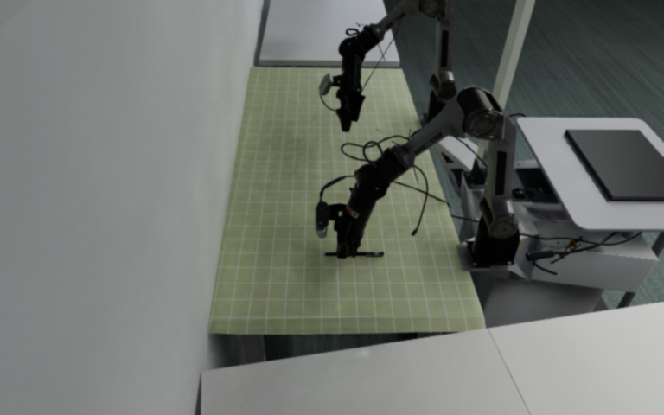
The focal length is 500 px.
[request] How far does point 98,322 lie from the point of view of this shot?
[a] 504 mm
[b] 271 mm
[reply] a
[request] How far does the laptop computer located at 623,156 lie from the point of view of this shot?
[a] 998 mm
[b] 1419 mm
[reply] b
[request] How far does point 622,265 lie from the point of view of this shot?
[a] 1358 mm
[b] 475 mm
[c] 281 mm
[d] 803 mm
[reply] a
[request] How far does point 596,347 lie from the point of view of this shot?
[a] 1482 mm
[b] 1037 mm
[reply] b
